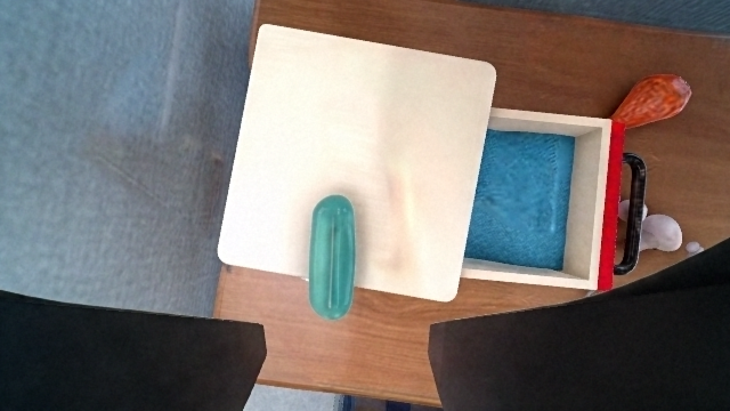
(1) What depth does the camera see the wooden drawer box at? Answer in a sentence.
Solution: It's 16.9 centimetres away.
(2) Depth to the drawer at (595, 249), please. Tell me briefly.
Solution: Approximately 18.3 centimetres.
(3) real length of the green capsule-shaped toy at (339, 232)? Answer in a sentence.
Solution: I'd say 6.5 centimetres.
(4) Can I get the width of the green capsule-shaped toy at (339, 232)? Tell me briefly.
Solution: About 2.4 centimetres.
